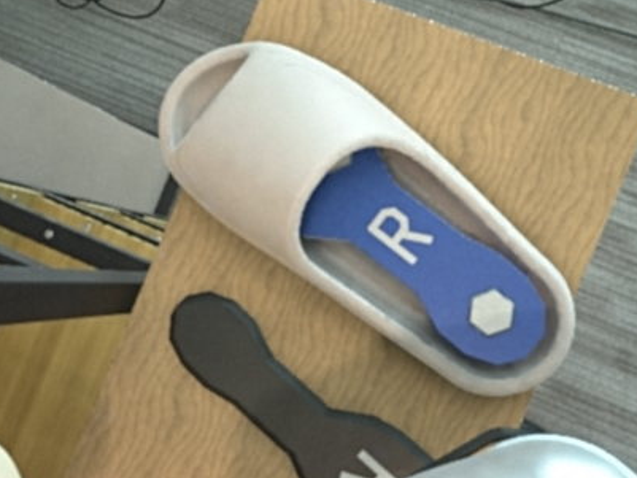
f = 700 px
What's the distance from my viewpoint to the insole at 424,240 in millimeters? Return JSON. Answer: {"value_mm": 371}
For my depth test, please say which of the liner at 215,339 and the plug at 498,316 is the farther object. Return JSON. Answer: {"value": "liner"}
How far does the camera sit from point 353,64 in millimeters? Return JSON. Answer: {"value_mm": 423}
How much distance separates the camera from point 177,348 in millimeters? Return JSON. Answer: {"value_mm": 427}
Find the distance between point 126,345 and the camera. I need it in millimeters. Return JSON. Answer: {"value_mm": 436}
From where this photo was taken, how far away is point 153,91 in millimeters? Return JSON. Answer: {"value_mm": 1274}
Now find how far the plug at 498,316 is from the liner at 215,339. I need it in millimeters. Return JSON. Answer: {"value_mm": 168}
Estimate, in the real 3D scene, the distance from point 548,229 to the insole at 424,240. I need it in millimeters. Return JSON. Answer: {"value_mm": 80}
